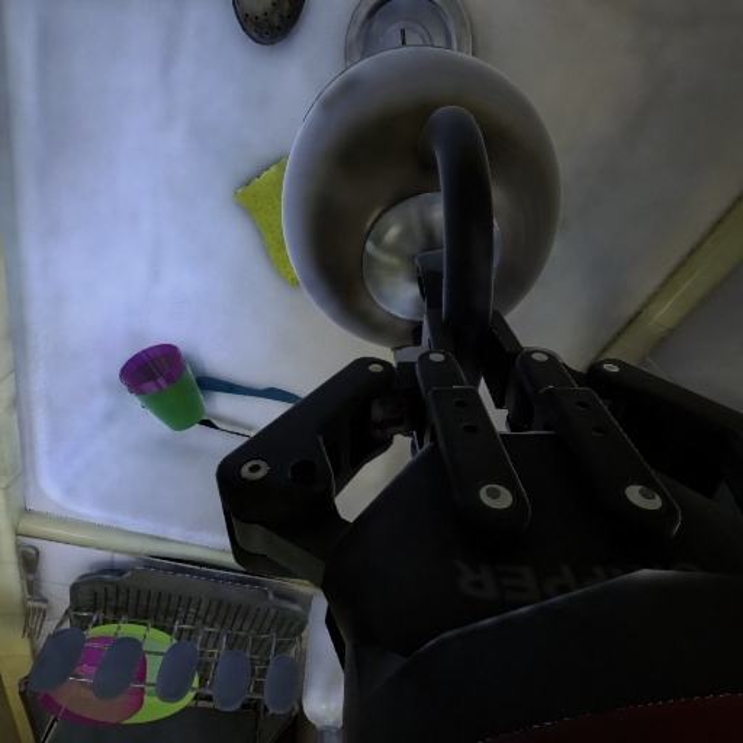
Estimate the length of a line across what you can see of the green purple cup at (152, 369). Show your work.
True size ~ 7.7 cm
Edge pixels: (123, 384), (181, 355)
Size in the image = sqrt((181 - 123)**2 + (384 - 355)**2) = 65 px
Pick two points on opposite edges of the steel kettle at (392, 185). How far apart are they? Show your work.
True size ~ 16.2 cm
Edge pixels: (297, 134), (543, 267)
Size in the image = sqrt((543 - 297)**2 + (267 - 134)**2) = 280 px
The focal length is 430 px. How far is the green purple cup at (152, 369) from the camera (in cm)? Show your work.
Distance from the camera = focal length * true size / size in the image = 430 * 7.7 / 65 = 50.9 cm
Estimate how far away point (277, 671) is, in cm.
51.0
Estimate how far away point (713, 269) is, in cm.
32.0
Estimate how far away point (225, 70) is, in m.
0.391
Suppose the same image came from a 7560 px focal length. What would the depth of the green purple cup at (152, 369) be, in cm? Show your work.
Distance from the camera = focal length * true size / size in the image = 7560 * 7.7 / 65 = 895.6 cm
